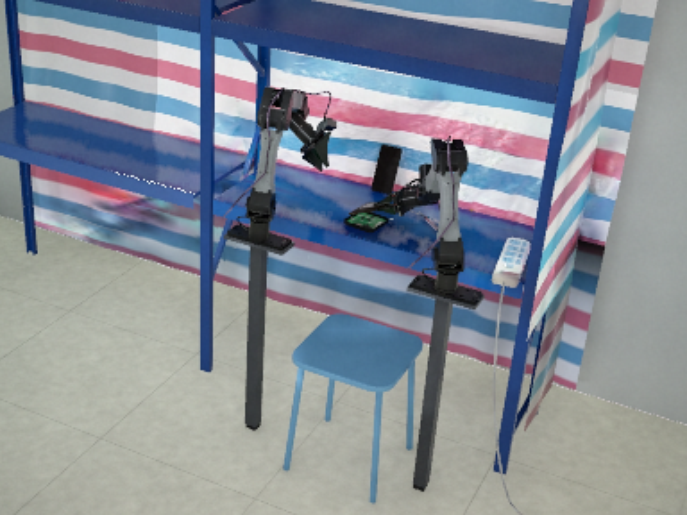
> Between pixel (394, 238) and pixel (331, 292), which is at greater depth?
pixel (331, 292)
> Between the white power strip at (507, 274) and the black phone at (389, 174), which is at greater depth?
the black phone
> depth of the stool at (358, 356)
Round it.
3.2 m
> Range to pixel (281, 229)? Round it.
3.4 m
> Can you tell how far pixel (140, 179) is from the camera? Round it.
3.6 m
